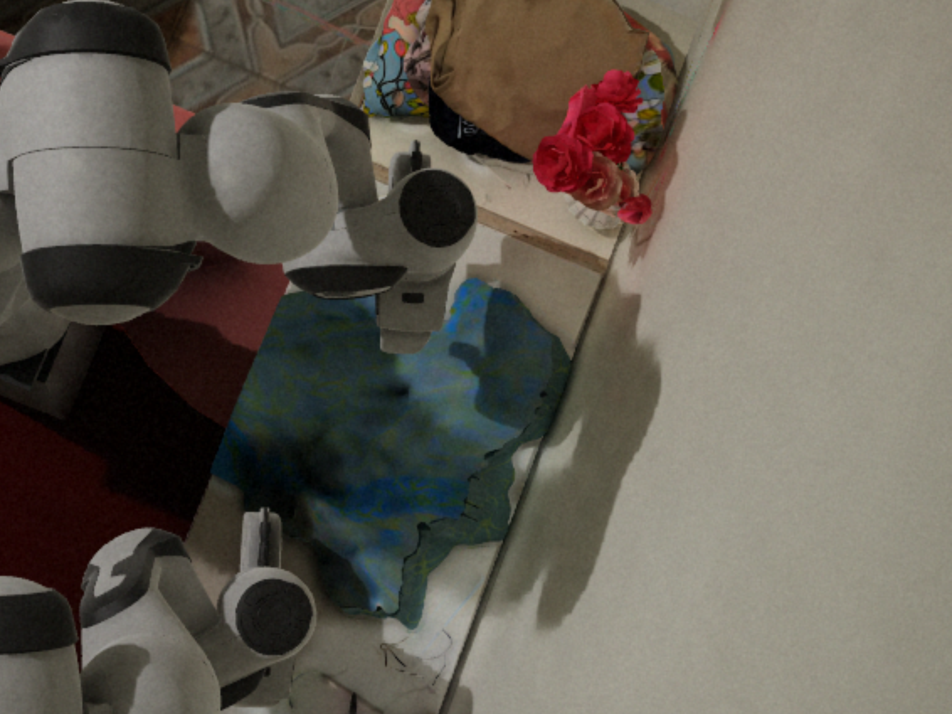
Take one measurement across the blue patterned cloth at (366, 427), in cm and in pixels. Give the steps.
Real span ~ 31.5 cm
Endpoints: (245, 379), (511, 486)
Span in the image = sqrt((511 - 245)**2 + (486 - 379)**2) = 287 px
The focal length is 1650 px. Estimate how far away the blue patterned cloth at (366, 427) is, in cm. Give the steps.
Depth = focal length * real span / span in the image = 1650 * 31.5 / 287 = 181.1 cm
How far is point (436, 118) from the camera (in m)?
1.798
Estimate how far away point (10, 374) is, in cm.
172.6
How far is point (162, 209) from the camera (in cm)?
110.7
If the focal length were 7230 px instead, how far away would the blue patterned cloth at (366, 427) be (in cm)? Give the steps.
Depth = focal length * real span / span in the image = 7230 * 31.5 / 287 = 793.5 cm
